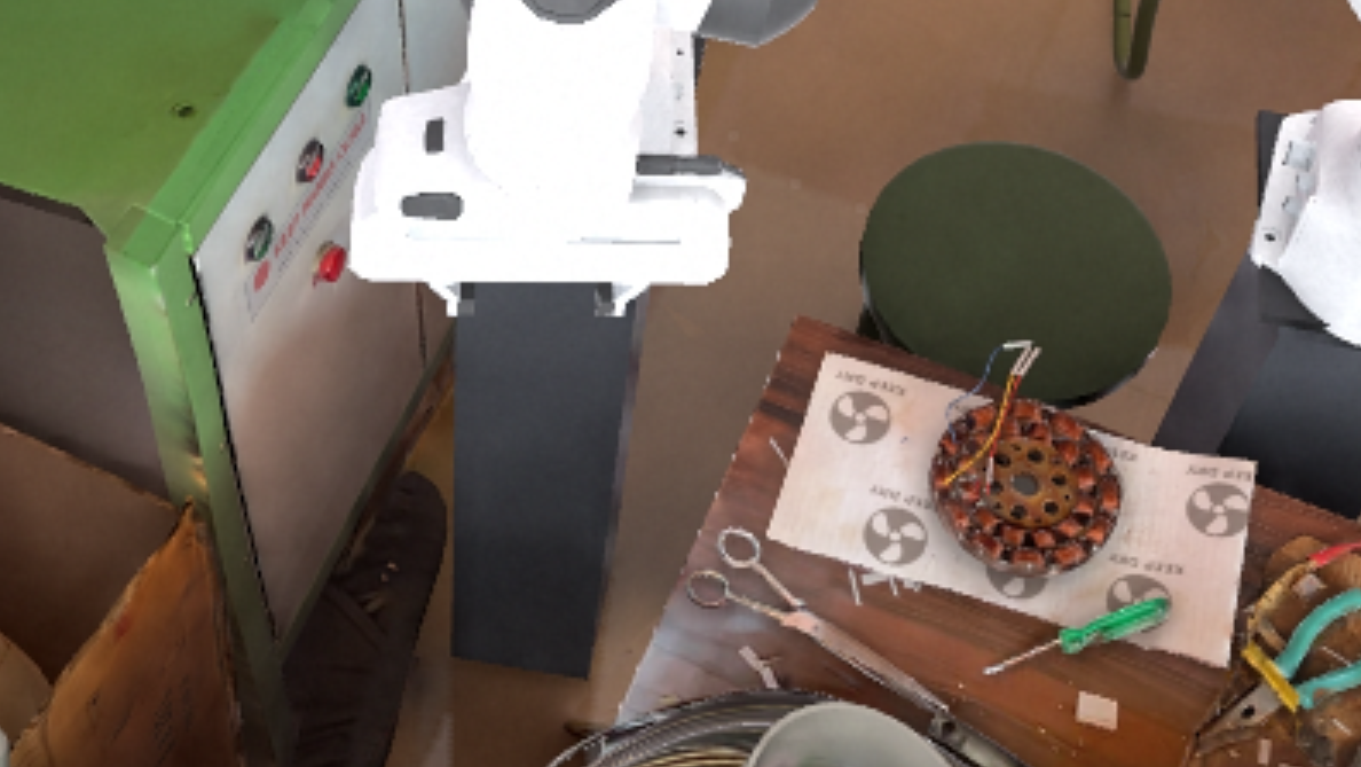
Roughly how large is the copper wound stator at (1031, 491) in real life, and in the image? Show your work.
Real size: about 13.2 cm
Endpoints: (938, 444), (1113, 532)
Size in pixels = sqrt((1113 - 938)^2 + (532 - 444)^2) = 196 px
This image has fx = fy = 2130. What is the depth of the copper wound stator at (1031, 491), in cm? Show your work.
Distance = focal length * real size / size in pixels = 2130 * 13.2 / 196 = 143.4 cm
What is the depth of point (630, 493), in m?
2.30
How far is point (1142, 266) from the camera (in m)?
2.03
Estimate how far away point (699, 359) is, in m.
2.42
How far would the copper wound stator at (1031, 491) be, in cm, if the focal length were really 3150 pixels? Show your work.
Distance = focal length * real size / size in pixels = 3150 * 13.2 / 196 = 212.1 cm
